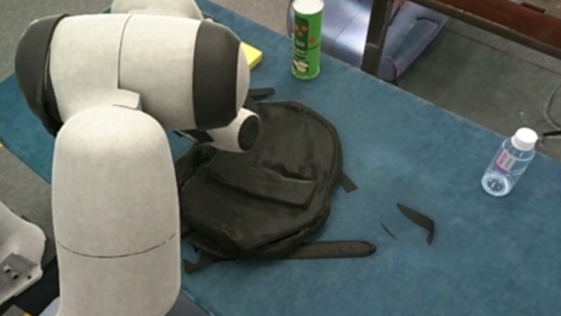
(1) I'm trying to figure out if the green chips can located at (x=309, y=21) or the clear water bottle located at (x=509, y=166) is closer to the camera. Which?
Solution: the clear water bottle
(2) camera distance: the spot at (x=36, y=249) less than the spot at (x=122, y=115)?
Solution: no
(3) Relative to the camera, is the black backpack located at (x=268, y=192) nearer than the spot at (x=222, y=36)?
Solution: no
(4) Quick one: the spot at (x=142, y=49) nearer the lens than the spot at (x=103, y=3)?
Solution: yes
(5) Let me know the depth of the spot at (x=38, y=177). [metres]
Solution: 1.973 m
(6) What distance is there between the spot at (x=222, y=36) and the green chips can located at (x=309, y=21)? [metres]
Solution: 0.699 m
